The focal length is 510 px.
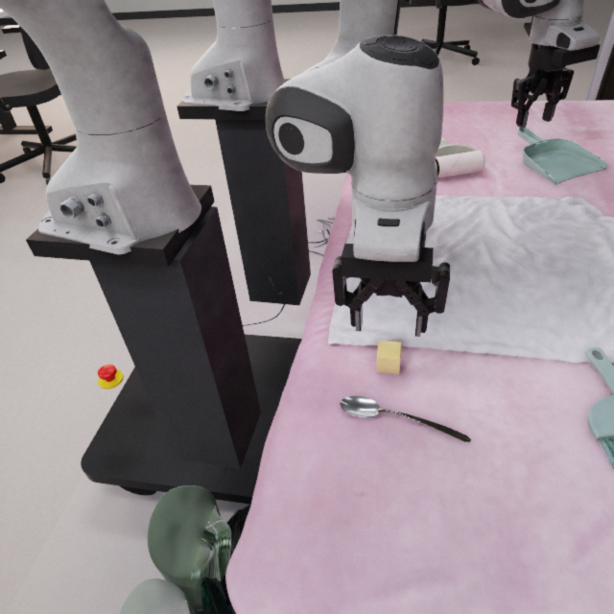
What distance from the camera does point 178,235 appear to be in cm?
67.9

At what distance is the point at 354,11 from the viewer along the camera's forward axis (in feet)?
1.705

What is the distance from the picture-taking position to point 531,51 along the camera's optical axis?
1.035 meters

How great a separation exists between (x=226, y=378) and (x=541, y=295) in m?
0.530

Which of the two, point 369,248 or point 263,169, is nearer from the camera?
point 369,248

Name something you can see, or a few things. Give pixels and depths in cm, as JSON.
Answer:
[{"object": "green dustpan", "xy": [541, 153], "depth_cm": 115.3}, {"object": "yellow cube", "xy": [384, 362], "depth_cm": 68.4}, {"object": "metal spoon", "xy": [361, 410], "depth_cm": 65.3}]

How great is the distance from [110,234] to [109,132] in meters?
0.138

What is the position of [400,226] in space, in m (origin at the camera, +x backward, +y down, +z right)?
(-0.493, -0.078, 0.091)

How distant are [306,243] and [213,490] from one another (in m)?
0.668

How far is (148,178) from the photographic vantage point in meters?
0.629

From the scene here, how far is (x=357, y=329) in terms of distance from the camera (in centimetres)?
66.5

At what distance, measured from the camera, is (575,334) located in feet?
2.377

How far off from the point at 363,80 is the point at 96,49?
287 millimetres

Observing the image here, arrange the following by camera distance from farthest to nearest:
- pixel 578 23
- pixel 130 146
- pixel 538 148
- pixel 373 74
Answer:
pixel 538 148, pixel 578 23, pixel 130 146, pixel 373 74

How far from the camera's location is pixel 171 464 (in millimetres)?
1262

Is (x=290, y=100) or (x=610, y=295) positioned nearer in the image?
(x=290, y=100)

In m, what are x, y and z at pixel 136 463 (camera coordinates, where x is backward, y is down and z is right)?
(-1.271, 0.392, -0.426)

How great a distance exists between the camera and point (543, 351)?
2.310 ft
